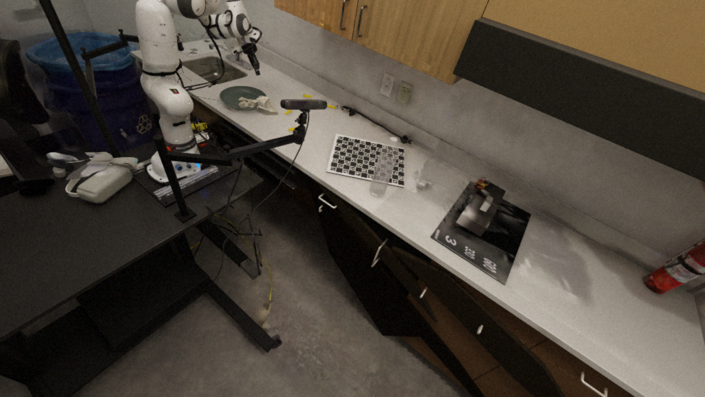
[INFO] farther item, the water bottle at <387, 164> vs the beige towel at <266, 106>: The beige towel.
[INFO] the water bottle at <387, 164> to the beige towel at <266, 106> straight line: 0.8 m.
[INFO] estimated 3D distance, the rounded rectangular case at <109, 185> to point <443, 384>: 1.9 m.
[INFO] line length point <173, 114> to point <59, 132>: 2.0 m.
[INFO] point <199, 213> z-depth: 1.2 m.
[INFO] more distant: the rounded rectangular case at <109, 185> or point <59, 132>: Point <59, 132>.
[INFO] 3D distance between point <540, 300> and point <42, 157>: 3.4 m.
